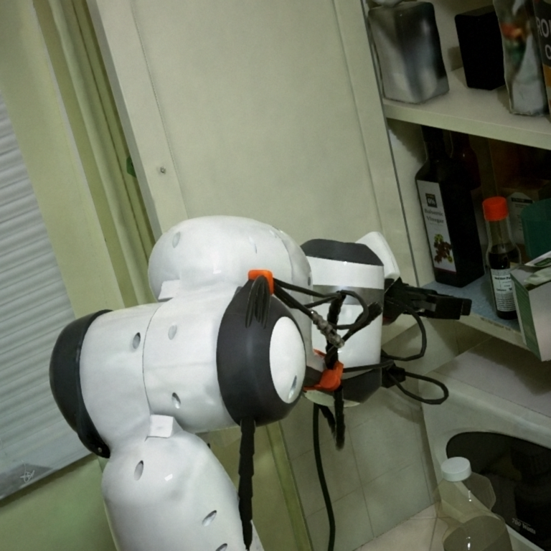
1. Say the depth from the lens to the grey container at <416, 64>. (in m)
Close to 1.65 m.
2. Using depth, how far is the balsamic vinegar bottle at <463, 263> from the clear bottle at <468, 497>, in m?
My estimate is 0.35 m.
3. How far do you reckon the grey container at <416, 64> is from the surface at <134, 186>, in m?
My estimate is 0.42 m.
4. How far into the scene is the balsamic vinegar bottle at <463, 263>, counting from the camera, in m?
It's about 1.80 m away.
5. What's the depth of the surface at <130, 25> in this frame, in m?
I'd estimate 1.39 m.
